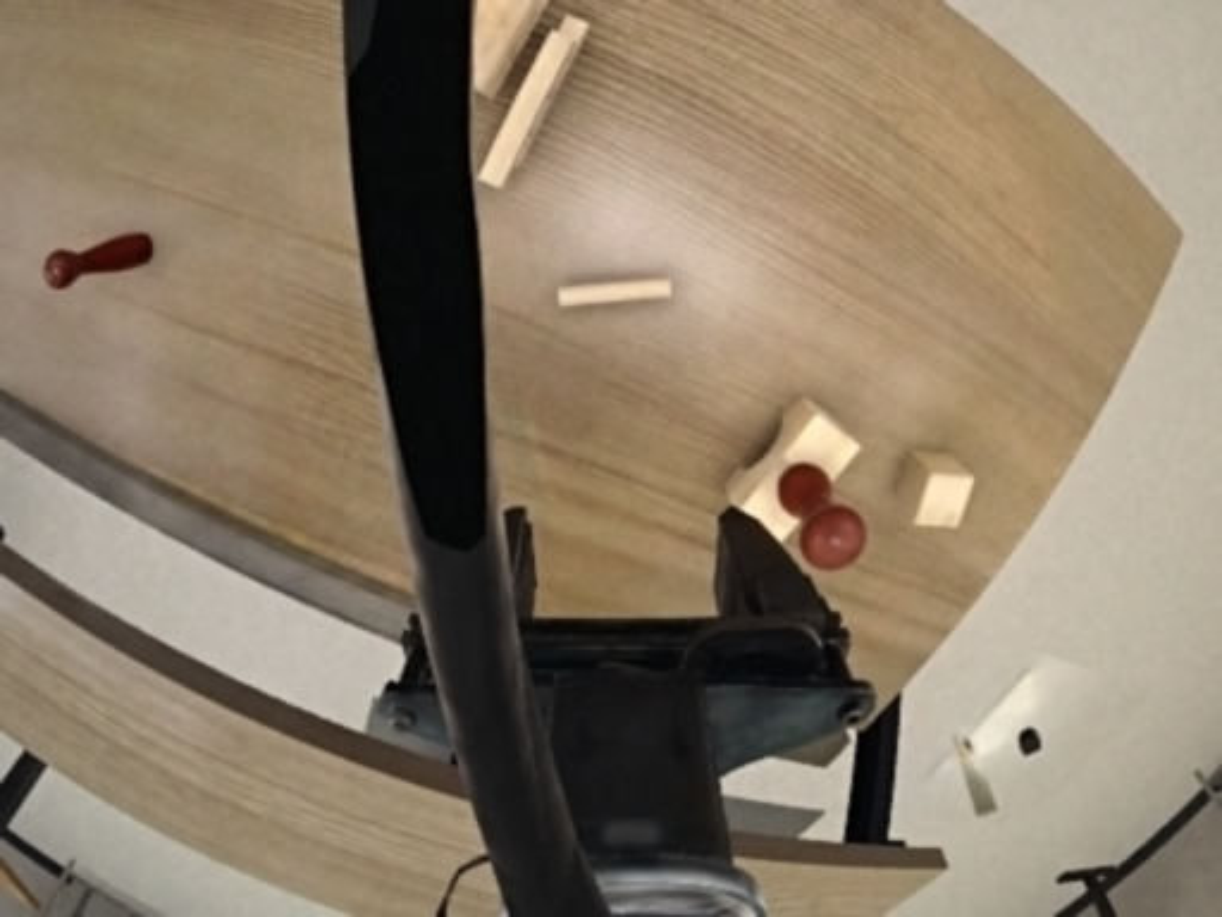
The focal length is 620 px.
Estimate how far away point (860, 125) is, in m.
0.233
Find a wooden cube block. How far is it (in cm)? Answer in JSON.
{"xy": [927, 495], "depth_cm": 27.7}
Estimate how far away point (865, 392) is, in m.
0.286
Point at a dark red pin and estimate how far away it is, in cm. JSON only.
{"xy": [58, 278], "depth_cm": 18.6}
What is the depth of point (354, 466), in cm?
30.1
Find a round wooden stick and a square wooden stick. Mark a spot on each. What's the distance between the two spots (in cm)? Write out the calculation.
Round wooden stick: pixel (614, 290), depth: about 25.8 cm
Square wooden stick: pixel (578, 27), depth: about 20.9 cm
Gap across the image: about 10.5 cm
Depth gap = 25.8 - 20.9 = 4.9 cm
Straight-line distance = sqrt(gap across the image^2 + depth gap^2) = sqrt(10.5^2 + 4.9^2) = 11.6 cm
